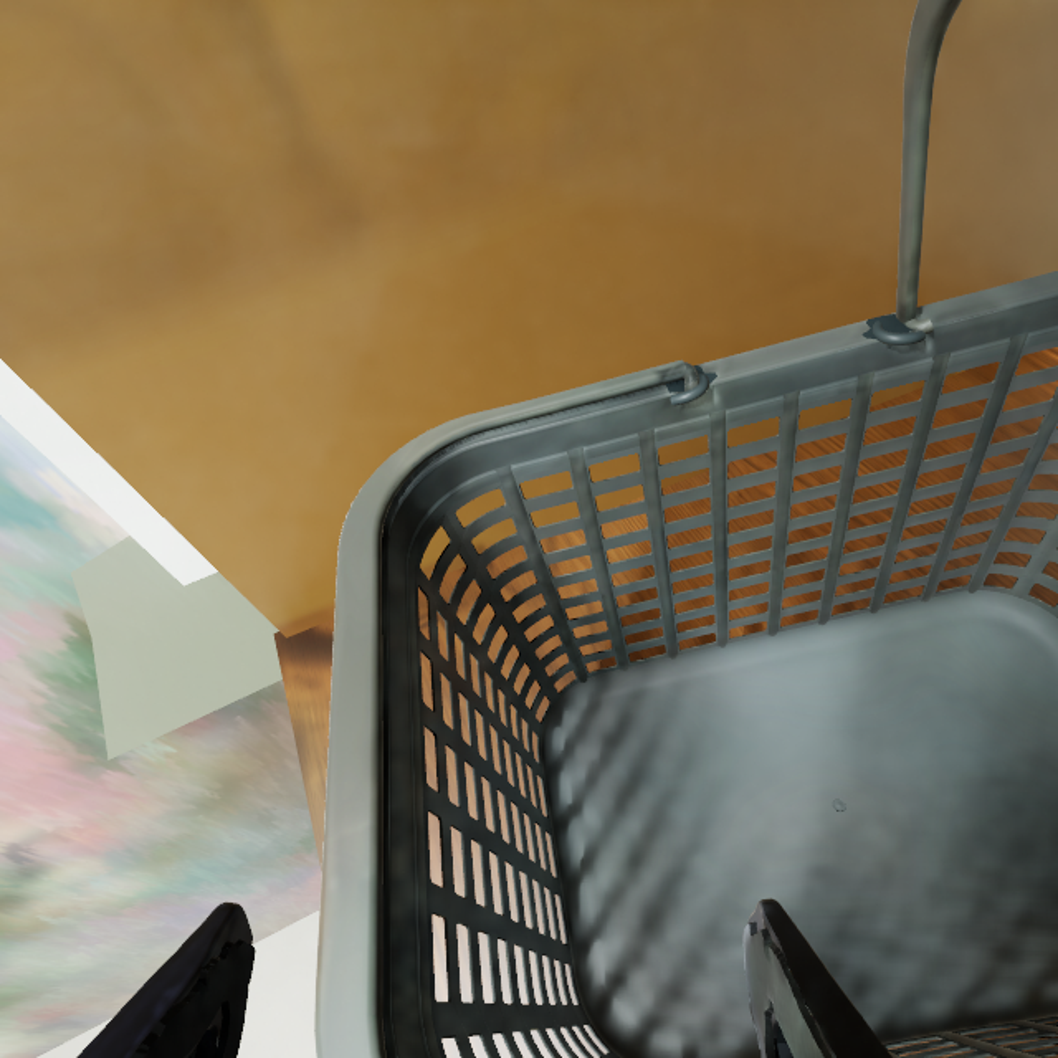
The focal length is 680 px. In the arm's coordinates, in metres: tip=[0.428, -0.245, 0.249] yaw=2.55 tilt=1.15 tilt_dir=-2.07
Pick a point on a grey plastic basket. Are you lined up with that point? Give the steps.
Grey plastic basket: at (901, 729)
Where the gripper would land if lowered straight down: (649, 1025)
Error right in the picture ≈ 0.179 m
Error up in the picture ≈ 0.154 m
Picture right, in the arm's axes = (cos(yaw), sin(yaw)) = (cos(2.55), sin(2.55)) = (-0.830, 0.558)
Picture up, in the arm's axes = (-sin(yaw), cos(yaw)) = (-0.558, -0.830)
Move = error right × picture right + error up × picture up = 0.179 × (-0.830, 0.558) + 0.154 × (-0.558, -0.830) = (-0.235, -0.028) m
New position = tip + move = (0.428, -0.245) + (-0.235, -0.028) = (0.193, -0.273) m
Distance to move = √((-0.235)² + (-0.028)²) = 0.237 m
Lined up (within 0.02 m)? 0.237 ≥ 0.02, so no
